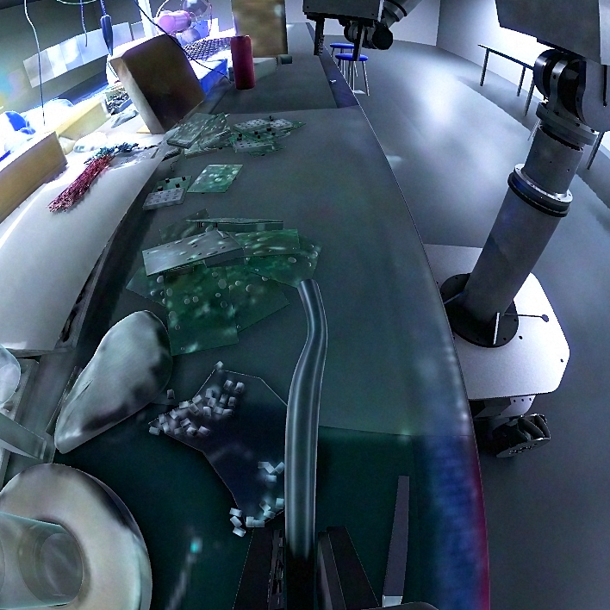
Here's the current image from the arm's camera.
**Is the point at [492, 295] nearer to the camera than the point at [35, 142], or the other way round?**
the point at [35, 142]

**What's the camera's distance to the green circuit board at pixel [261, 226] (metres)?**
approx. 0.285m

**I'm checking: the clear bottle at pixel [21, 556] further than 0.04m from the camera? Reply YES or NO.**
YES

**What's the distance to the point at [58, 379] from the camera position (metres)?**
approx. 0.243m

**I'd like the distance from the camera to the dark flat tray at pixel [235, 403]. Measure in metres.**
approx. 0.228m

**Please compare the point at [319, 391] and the point at [124, 99] and say which is nearer to the camera.**
the point at [319, 391]

**Camera distance of the point at [469, 502] (metres)?**
approx. 0.185m

**Please verify whether the lens is less than 0.2m from the point at [86, 189]. Reply YES or NO.**
NO

